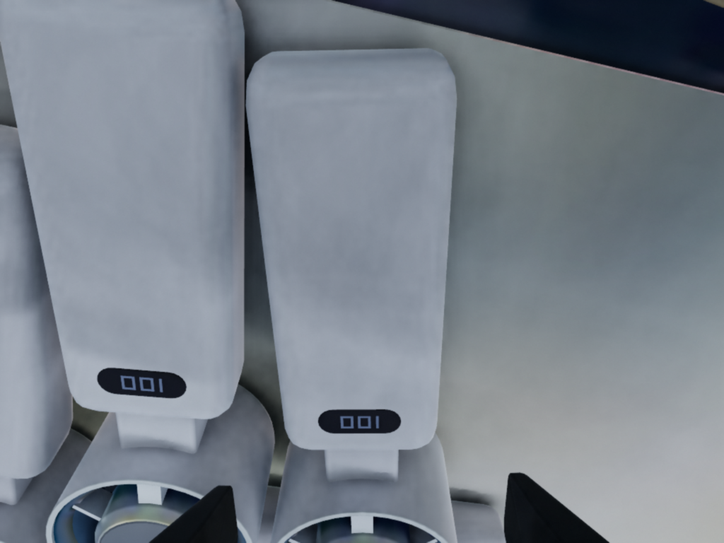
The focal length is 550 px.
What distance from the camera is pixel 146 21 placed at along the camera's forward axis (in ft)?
0.306

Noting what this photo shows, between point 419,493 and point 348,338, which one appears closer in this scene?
point 348,338

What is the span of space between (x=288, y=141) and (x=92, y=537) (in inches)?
5.39

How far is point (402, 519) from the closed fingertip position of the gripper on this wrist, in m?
0.044

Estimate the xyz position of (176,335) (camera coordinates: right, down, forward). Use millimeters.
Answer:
(-42, 15, 124)

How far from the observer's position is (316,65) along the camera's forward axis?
0.102 m

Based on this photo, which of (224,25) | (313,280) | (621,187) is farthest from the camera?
(621,187)

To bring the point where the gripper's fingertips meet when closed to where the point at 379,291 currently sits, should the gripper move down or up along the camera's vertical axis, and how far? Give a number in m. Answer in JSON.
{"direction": "up", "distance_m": 0.042}

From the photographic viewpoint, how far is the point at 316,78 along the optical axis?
10.1cm

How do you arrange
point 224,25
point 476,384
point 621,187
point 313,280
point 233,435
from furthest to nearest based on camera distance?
point 476,384
point 233,435
point 621,187
point 313,280
point 224,25

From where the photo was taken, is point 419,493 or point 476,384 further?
point 476,384

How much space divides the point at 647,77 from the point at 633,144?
16 mm

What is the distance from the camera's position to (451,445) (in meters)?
0.203

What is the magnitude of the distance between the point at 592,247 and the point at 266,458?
11.8 cm

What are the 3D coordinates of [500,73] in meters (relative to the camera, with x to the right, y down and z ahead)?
(0.031, -0.044, 0.122)

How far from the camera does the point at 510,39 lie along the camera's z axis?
0.121 metres

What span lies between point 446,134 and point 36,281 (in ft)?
0.326

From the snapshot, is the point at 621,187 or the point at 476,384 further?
the point at 476,384

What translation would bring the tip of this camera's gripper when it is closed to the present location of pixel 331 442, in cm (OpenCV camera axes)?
(-0.9, -0.2, 3.4)

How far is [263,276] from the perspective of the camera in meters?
0.157

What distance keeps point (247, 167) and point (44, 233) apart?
0.048m

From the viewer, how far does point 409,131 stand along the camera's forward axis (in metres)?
0.103

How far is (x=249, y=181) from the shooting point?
139mm

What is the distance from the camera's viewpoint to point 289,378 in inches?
5.23

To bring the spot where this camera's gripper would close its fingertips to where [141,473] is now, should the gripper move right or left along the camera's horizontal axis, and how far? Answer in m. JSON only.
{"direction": "left", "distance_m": 0.058}

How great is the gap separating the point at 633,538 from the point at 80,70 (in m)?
0.271

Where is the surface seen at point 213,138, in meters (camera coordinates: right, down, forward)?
(-0.028, -0.025, 0.104)
